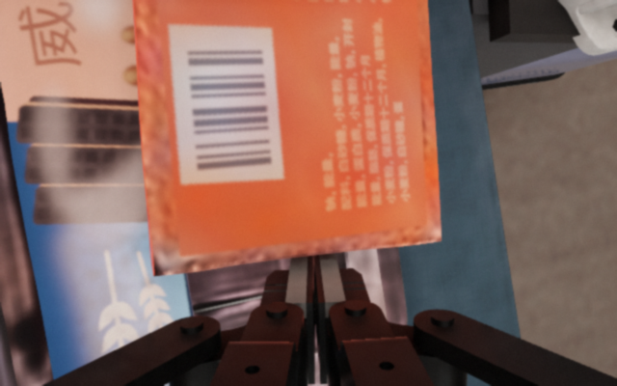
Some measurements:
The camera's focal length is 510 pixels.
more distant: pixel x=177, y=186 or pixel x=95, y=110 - Pixel x=95, y=110
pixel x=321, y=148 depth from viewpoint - 14 centimetres
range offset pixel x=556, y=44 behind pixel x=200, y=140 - 24 centimetres
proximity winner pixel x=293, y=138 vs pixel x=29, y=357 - Pixel x=293, y=138
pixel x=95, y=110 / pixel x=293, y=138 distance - 8 centimetres
